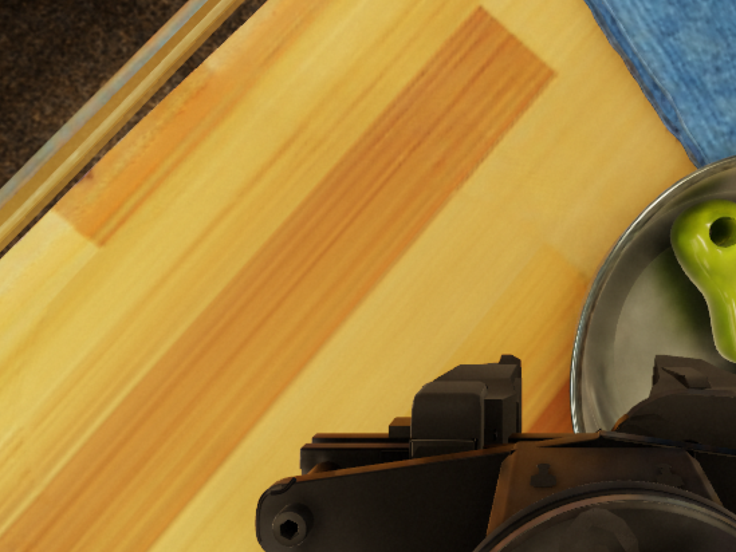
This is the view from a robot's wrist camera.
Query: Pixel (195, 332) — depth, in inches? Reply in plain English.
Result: Maybe 9.3 inches.
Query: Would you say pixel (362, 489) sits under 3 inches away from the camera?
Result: No.
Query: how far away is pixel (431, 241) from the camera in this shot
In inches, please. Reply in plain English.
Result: That's 9.2 inches.
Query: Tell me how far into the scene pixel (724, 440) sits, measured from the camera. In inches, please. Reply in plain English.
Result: Estimated at 4.9 inches.
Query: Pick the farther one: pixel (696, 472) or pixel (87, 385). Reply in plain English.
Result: Farther: pixel (87, 385)
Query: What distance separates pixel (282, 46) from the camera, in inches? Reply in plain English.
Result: 9.0 inches or so.
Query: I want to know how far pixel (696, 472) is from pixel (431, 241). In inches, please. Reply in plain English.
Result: 5.2 inches
